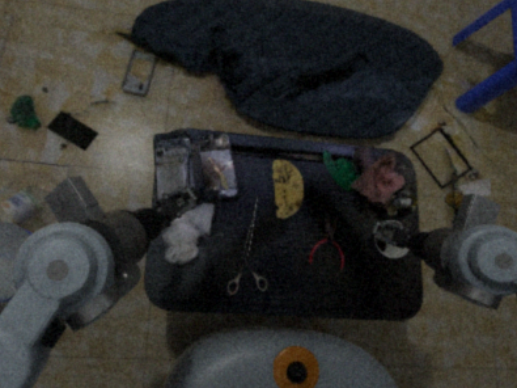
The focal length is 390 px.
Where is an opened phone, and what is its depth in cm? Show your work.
Location: (217, 144)
Endpoints: (212, 133), (223, 199)
Span in pixels = √((223 − 212)² + (199 − 133)²) = 67 px
Real span ≈ 15.1 cm
Distance = focal length × real span / span in pixels = 390 × 15.1 / 67 = 87.9 cm
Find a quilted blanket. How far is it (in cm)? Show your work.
Location: (304, 76)
Endpoints: (132, 28), (427, 94)
Span in pixels = √((427 − 132)² + (94 − 28)²) = 302 px
Real span ≈ 94.7 cm
Distance = focal length × real span / span in pixels = 390 × 94.7 / 302 = 122.3 cm
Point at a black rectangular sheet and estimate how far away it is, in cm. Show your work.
Location: (80, 133)
Endpoints: (54, 119), (91, 141)
Span in pixels = √((91 − 54)² + (141 − 119)²) = 43 px
Real span ≈ 12.1 cm
Distance = focal length × real span / span in pixels = 390 × 12.1 / 43 = 109.7 cm
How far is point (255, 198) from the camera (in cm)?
86.6
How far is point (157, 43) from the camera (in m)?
1.17
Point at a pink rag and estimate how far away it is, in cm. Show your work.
Location: (369, 182)
Endpoints: (359, 176), (404, 180)
Span in pixels = √((404 − 359)² + (180 − 176)²) = 45 px
Real span ≈ 10.4 cm
Distance = focal length × real span / span in pixels = 390 × 10.4 / 45 = 90.1 cm
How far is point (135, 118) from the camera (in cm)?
114.2
